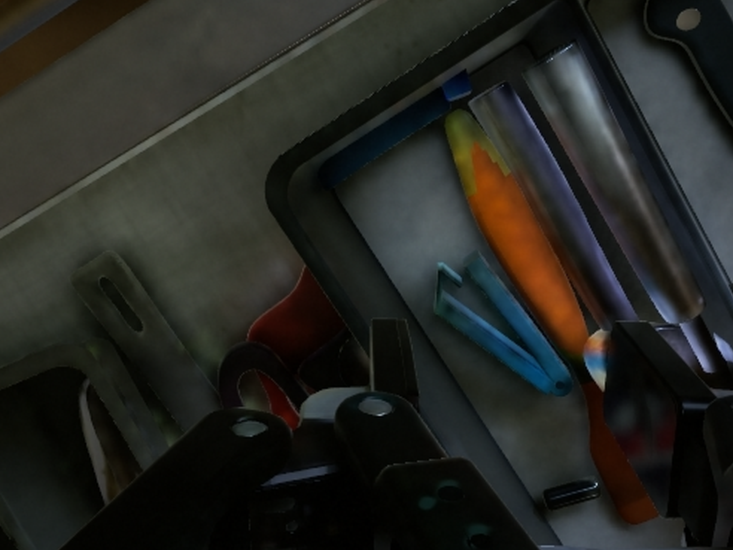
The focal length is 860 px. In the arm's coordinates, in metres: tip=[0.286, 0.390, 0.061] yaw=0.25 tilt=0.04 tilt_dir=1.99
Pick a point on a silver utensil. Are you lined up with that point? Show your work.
Silver utensil: pixel (662, 272)
Where the gripper would land: (439, 210)
Gap right in the image ≈ 0.069 m
Gap up in the image ≈ -0.012 m
Image right, in the arm's axes = (cos(yaw), sin(yaw)) = (cos(0.25), sin(0.25)) = (0.969, 0.247)
Image up, in the arm's axes = (-sin(yaw), cos(yaw)) = (-0.247, 0.969)
Move = gap right × image right + gap up × image up = 0.069 × (0.969, 0.247) + (-0.012) × (-0.247, 0.969) = (0.070, 0.005) m
New position = tip + move = (0.286, 0.390) + (0.070, 0.005) = (0.356, 0.395) m
Distance to move = √(0.070² + 0.005²) = 0.070 m
Lined up (within 0.02 m)? 0.070 ≥ 0.02, so no
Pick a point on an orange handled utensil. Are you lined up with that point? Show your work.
Orange handled utensil: pixel (532, 266)
Where the gripper would land: (439, 210)
Gap right in the image ≈ 0.033 m
Gap up in the image ≈ -0.017 m
Image right, in the arm's axes = (cos(yaw), sin(yaw)) = (cos(0.25), sin(0.25)) = (0.969, 0.247)
Image up, in the arm's axes = (-sin(yaw), cos(yaw)) = (-0.247, 0.969)
Move = gap right × image right + gap up × image up = 0.033 × (0.969, 0.247) + (-0.017) × (-0.247, 0.969) = (0.036, -0.008) m
New position = tip + move = (0.286, 0.390) + (0.036, -0.008) = (0.322, 0.382) m
Distance to move = √(0.036² + (-0.008)²) = 0.037 m
Lined up (within 0.02 m)? 0.037 ≥ 0.02, so no
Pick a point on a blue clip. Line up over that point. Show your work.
Blue clip: pixel (329, 175)
Where the gripper would land: (439, 210)
Gap right in the image ≈ -0.038 m
Gap up in the image ≈ 0.015 m
Image right, in the arm's axes = (cos(yaw), sin(yaw)) = (cos(0.25), sin(0.25)) = (0.969, 0.247)
Image up, in the arm's axes = (-sin(yaw), cos(yaw)) = (-0.247, 0.969)
Move = gap right × image right + gap up × image up = -0.038 × (0.969, 0.247) + 0.015 × (-0.247, 0.969) = (-0.041, 0.005) m
New position = tip + move = (0.286, 0.390) + (-0.041, 0.005) = (0.245, 0.395) m
Distance to move = √((-0.041)² + 0.005²) = 0.041 m
Lined up before moving (within 0.02 m)? 0.041 ≥ 0.02, so no
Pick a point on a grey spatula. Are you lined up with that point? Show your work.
Grey spatula: pixel (189, 392)
Where the gripper would land: (439, 210)
Gap right in the image ≈ -0.094 m
Gap up in the image ≈ -0.075 m
Image right, in the arm's axes = (cos(yaw), sin(yaw)) = (cos(0.25), sin(0.25)) = (0.969, 0.247)
Image up, in the arm's axes = (-sin(yaw), cos(yaw)) = (-0.247, 0.969)
Move = gap right × image right + gap up × image up = -0.094 × (0.969, 0.247) + (-0.075) × (-0.247, 0.969) = (-0.073, -0.096) m
New position = tip + move = (0.286, 0.390) + (-0.073, -0.096) = (0.213, 0.294) m
Distance to move = √((-0.073)² + (-0.096)²) = 0.121 m
Lined up (within 0.02 m)? 0.121 ≥ 0.02, so no
